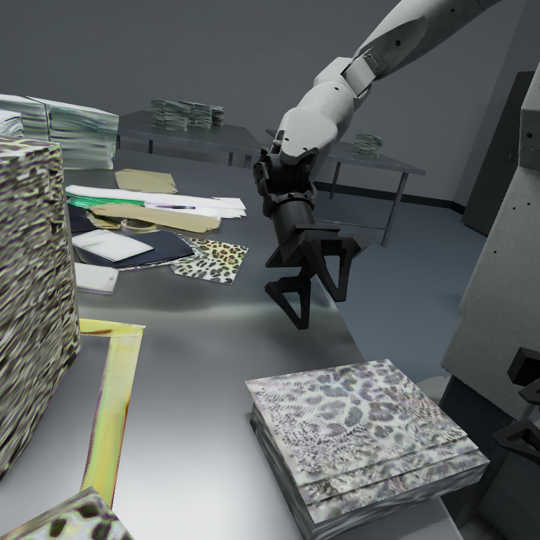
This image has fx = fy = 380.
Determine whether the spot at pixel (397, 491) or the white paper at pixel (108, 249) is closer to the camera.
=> The spot at pixel (397, 491), I think.
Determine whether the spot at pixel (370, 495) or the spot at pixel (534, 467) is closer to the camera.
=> The spot at pixel (370, 495), I think.
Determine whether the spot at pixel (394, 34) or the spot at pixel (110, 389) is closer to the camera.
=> The spot at pixel (110, 389), I think.
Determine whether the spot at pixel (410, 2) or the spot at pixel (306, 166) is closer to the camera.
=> The spot at pixel (306, 166), I think.
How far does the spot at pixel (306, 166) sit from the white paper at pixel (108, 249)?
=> About 39.4 cm.
